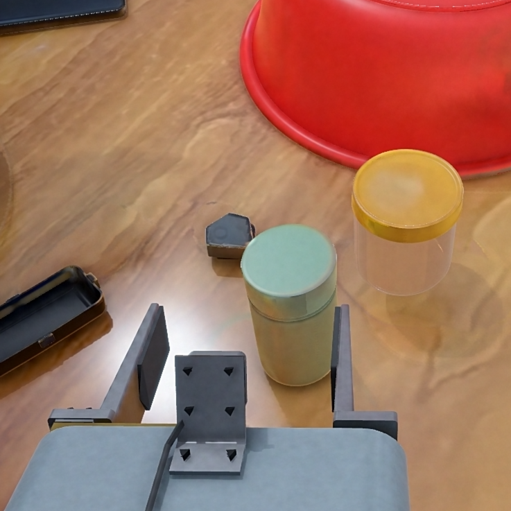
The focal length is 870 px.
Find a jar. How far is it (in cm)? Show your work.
Pixel: (421, 262)
Opposite edges: (354, 252), (450, 261)
Size in pixels = sqrt((450 - 354)^2 + (261 - 252)^2) = 96 px
True size ≈ 7.9 cm
Depth = focal length * true size / size in pixels = 870 * 7.9 / 96 = 71.6 cm
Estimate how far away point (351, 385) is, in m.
0.391
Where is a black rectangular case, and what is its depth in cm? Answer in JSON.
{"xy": [43, 310], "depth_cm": 71.4}
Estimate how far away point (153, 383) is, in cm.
43.0
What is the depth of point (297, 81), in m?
0.814
